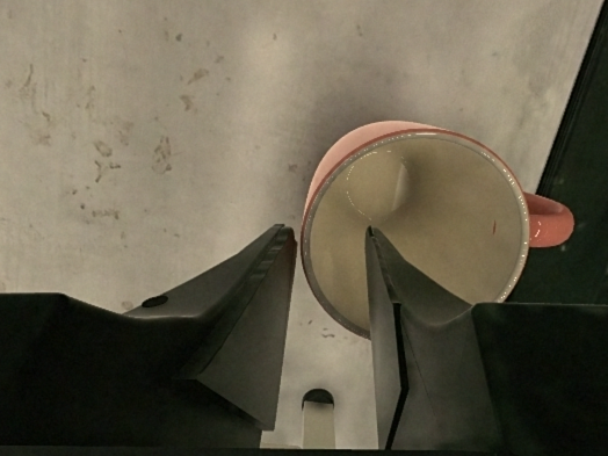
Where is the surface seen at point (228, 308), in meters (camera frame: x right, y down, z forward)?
(-0.015, 0.017, 0.085)

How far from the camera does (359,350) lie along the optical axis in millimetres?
273

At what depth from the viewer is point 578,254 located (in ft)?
0.778

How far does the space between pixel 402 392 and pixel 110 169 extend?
0.722 feet

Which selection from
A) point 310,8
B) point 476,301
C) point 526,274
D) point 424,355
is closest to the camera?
point 424,355

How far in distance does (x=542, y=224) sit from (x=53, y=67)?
0.253m

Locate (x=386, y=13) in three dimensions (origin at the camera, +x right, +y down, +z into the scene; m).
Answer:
(0.046, -0.116, 0.202)

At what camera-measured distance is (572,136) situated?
0.699ft

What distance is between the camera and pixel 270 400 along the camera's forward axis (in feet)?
0.379

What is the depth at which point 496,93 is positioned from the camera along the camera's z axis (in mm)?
212

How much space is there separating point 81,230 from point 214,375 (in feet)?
0.721

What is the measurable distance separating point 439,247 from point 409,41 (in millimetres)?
114

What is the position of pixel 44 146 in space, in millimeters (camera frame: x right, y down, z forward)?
(-143, -46, 236)

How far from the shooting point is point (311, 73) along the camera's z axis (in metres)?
0.215

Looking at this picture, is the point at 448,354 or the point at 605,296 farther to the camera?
the point at 605,296

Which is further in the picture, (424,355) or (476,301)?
(476,301)

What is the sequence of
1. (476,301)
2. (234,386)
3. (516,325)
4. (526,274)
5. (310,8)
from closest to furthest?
1. (516,325)
2. (234,386)
3. (476,301)
4. (310,8)
5. (526,274)

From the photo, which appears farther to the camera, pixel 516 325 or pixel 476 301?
pixel 476 301

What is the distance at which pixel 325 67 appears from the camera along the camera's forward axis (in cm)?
21.3

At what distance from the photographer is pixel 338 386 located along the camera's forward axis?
283 mm

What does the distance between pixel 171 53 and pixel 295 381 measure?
0.222m

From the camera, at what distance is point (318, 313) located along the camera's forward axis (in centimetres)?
26.4

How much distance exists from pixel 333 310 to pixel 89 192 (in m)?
0.175
